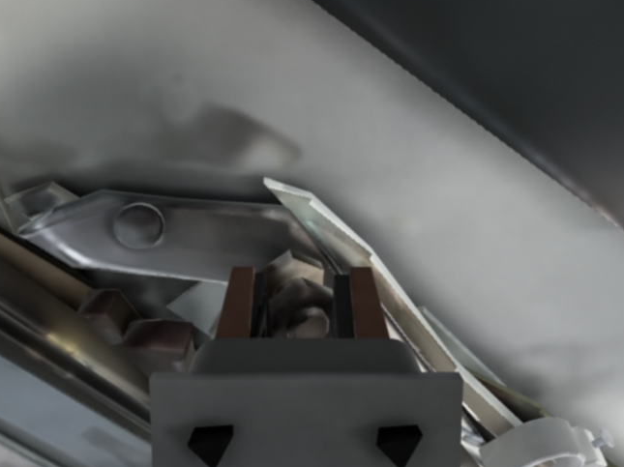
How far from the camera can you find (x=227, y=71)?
0.174 meters

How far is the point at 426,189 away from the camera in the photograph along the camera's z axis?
194mm

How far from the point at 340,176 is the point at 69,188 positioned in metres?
0.064

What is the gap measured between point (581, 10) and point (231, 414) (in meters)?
0.121

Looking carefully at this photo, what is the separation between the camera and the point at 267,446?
0.070m

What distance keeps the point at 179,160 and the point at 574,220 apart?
0.323ft

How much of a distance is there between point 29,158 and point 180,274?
43 mm

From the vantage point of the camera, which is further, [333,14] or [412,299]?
[412,299]

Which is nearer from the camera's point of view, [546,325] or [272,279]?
[272,279]

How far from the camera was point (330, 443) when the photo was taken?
2.76 inches

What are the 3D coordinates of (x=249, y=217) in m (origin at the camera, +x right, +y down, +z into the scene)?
(-0.014, -0.004, 0.183)

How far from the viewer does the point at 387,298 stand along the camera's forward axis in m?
0.197

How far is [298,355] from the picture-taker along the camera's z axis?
0.080 meters

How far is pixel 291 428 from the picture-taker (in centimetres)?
7.0

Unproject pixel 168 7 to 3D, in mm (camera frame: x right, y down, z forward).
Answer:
(-30, -47, 166)

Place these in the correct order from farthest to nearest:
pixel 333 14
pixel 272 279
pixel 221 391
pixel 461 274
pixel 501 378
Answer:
pixel 501 378 > pixel 461 274 > pixel 272 279 > pixel 333 14 > pixel 221 391

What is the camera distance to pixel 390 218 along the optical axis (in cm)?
19.8

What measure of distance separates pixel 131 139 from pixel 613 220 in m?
0.111

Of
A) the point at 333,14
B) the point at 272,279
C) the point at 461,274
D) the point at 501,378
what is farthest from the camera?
the point at 501,378

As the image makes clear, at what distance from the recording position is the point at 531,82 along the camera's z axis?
0.165 metres

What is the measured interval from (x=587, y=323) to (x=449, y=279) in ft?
0.142

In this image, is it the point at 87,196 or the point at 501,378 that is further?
the point at 501,378

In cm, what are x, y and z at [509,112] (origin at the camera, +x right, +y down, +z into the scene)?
(4.1, -2.5, 16.8)
